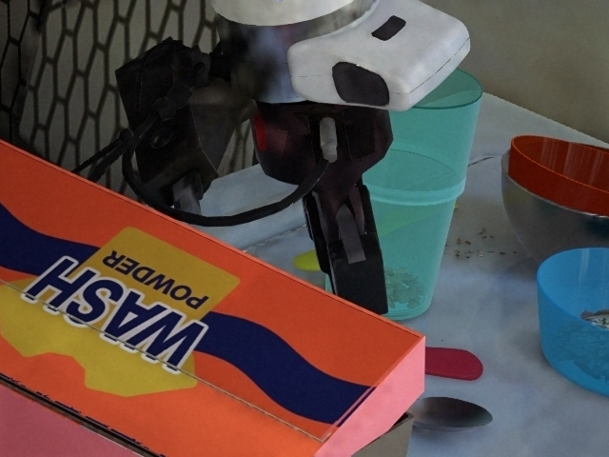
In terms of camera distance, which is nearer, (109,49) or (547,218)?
(547,218)

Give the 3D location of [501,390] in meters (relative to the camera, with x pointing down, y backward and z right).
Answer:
(0.093, -1.332, 0.113)

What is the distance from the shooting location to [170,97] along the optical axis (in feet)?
3.888

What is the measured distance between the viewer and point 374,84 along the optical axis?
117.1 centimetres

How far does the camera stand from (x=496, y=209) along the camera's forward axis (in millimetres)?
1578

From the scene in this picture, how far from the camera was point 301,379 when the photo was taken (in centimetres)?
83.2

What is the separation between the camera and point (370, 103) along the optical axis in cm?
117.9

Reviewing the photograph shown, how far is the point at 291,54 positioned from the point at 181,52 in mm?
74

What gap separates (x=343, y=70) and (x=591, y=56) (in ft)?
2.127

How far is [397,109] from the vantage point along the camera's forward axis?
1.173 m

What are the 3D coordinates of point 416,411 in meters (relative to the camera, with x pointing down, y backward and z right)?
(0.101, -1.291, 0.062)

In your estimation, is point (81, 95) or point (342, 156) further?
point (81, 95)

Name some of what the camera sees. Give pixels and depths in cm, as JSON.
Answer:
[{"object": "metal spoon", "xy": [423, 410], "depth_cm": 129.2}, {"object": "red spoon", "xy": [465, 363], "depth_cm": 134.1}, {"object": "blue bowl", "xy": [562, 331], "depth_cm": 133.3}]

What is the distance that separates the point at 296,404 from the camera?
0.822m

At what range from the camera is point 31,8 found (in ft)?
6.677

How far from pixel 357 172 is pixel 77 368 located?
16.47 inches

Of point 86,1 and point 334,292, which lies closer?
point 334,292

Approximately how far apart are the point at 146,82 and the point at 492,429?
10.64 inches
